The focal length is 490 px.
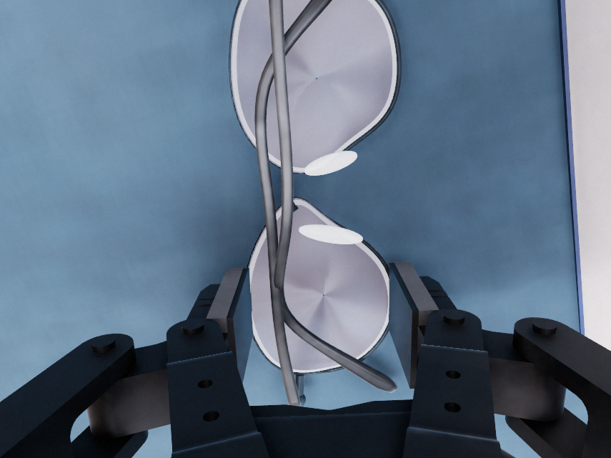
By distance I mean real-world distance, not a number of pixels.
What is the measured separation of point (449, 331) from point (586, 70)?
0.282 ft

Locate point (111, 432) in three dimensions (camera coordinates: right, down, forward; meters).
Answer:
(-0.042, 0.044, 0.106)

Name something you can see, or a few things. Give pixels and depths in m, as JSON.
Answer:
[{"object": "glasses", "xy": [286, 40], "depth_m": 0.124}]

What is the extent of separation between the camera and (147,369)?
107 millimetres

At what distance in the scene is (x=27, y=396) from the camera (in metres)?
0.091

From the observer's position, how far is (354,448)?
7.6 centimetres

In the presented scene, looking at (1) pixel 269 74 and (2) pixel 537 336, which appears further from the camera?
(1) pixel 269 74

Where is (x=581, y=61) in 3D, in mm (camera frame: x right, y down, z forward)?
(76, -46, 136)

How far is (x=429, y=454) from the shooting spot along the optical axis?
2.45 inches

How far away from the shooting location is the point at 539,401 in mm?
105

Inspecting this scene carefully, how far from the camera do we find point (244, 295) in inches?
5.51

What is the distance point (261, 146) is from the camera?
0.428 ft

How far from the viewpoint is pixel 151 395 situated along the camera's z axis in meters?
0.107

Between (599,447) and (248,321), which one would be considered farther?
(248,321)

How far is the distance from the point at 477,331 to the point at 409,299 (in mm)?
23

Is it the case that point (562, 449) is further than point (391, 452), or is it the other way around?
point (562, 449)

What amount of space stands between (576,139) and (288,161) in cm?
8.5

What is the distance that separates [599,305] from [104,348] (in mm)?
147
